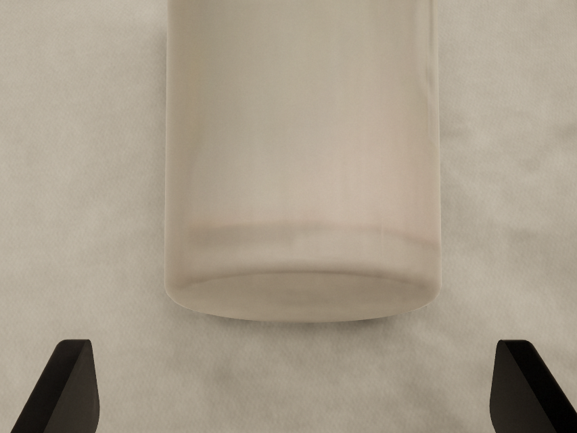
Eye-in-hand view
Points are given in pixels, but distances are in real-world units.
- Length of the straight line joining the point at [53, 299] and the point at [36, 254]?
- 20mm
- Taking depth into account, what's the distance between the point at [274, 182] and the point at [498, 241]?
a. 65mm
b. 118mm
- b
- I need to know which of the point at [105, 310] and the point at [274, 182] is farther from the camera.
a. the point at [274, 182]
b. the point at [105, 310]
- b
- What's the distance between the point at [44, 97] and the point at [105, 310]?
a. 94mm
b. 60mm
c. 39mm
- a
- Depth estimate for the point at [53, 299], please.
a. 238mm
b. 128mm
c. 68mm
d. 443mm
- a
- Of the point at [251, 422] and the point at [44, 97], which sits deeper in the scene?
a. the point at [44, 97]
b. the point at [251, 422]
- a
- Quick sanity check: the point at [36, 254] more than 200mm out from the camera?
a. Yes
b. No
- a
